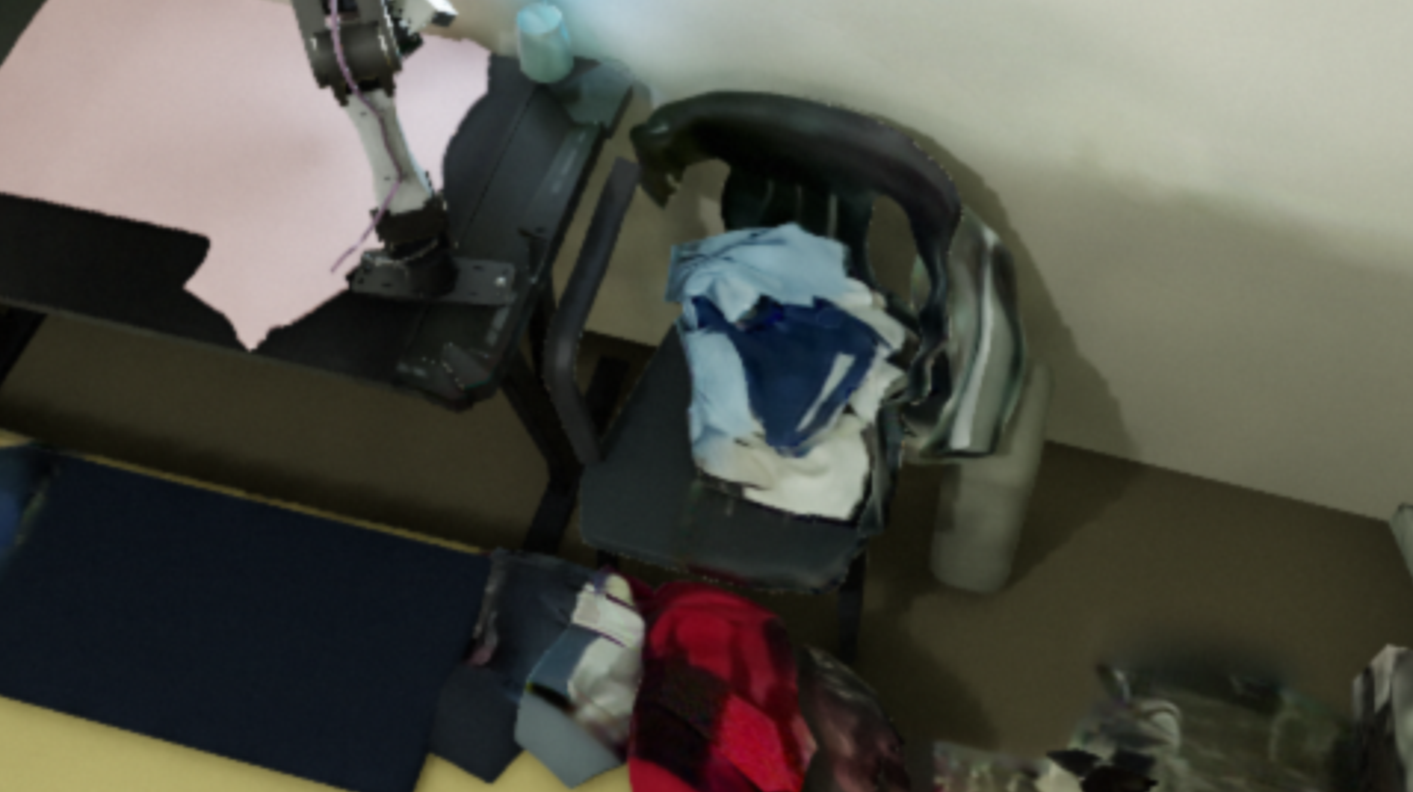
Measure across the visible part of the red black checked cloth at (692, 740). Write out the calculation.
Physical size: about 24.0 cm
Edges: (627, 731), (809, 758)
Apparent size = sqrt((809 - 627)^2 + (758 - 731)^2) = 184 px
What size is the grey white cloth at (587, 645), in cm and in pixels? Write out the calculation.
Physical size: about 30.6 cm
Edges: (563, 782), (601, 567)
Apparent size = sqrt((601 - 563)^2 + (782 - 567)^2) = 218 px
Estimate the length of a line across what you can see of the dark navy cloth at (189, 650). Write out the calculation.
Physical size: about 36.0 cm
Edges: (167, 741), (229, 493)
Apparent size = sqrt((229 - 167)^2 + (741 - 493)^2) = 256 px
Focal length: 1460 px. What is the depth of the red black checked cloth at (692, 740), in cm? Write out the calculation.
Distance = focal length * physical size / apparent size = 1460 * 24.0 / 184 = 190.4 cm
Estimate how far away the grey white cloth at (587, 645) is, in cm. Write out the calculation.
Distance = focal length * physical size / apparent size = 1460 * 30.6 / 218 = 204.9 cm
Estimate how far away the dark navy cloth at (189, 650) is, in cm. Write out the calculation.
Distance = focal length * physical size / apparent size = 1460 * 36.0 / 256 = 205.3 cm
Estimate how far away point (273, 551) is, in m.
2.022
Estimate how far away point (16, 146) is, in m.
1.980
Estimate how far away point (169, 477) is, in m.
2.109
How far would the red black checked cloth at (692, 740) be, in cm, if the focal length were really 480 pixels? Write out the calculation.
Distance = focal length * physical size / apparent size = 480 * 24.0 / 184 = 62.6 cm
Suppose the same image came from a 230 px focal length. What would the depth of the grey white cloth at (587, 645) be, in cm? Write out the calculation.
Distance = focal length * physical size / apparent size = 230 * 30.6 / 218 = 32.3 cm
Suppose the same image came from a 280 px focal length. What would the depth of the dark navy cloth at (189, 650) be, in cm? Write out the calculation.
Distance = focal length * physical size / apparent size = 280 * 36.0 / 256 = 39.4 cm
